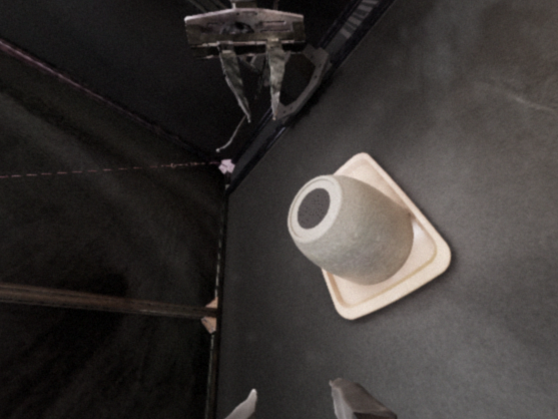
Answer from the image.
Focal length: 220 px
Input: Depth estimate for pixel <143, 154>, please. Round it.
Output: 27 in
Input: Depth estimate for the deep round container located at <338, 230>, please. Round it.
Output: 8 in
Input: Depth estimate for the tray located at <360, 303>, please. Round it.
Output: 10 in
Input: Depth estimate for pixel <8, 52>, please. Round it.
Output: 24 in
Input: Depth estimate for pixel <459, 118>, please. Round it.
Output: 10 in
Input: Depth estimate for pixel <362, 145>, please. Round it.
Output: 15 in
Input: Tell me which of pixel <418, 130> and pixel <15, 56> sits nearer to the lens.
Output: pixel <418, 130>
